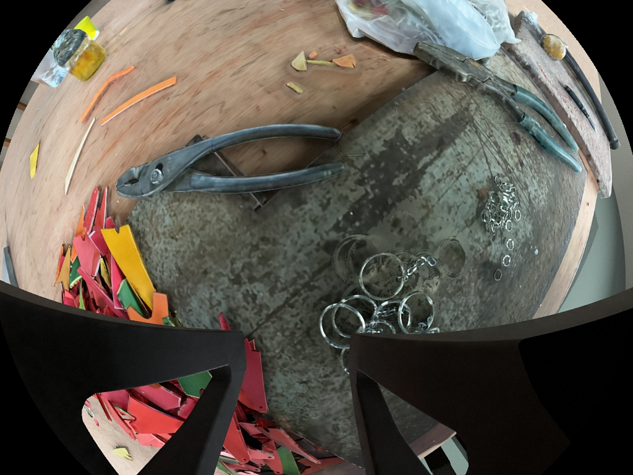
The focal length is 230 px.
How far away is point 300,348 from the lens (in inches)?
4.84

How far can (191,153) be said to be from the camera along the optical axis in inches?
4.59

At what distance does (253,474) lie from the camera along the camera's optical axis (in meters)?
0.13

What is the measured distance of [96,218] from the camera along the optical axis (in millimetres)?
137

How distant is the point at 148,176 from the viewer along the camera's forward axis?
117 millimetres

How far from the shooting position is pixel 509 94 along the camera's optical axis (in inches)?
4.67

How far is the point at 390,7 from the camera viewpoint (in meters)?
0.12

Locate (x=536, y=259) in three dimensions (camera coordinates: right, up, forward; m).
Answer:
(0.184, -0.018, 0.123)

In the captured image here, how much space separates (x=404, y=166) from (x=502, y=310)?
0.13 meters

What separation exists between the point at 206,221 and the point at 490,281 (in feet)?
0.63

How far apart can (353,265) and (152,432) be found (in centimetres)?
19.1

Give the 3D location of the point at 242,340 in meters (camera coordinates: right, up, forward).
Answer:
(-0.024, -0.033, 0.065)

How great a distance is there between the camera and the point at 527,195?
0.408ft

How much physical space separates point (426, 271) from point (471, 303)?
0.05 meters
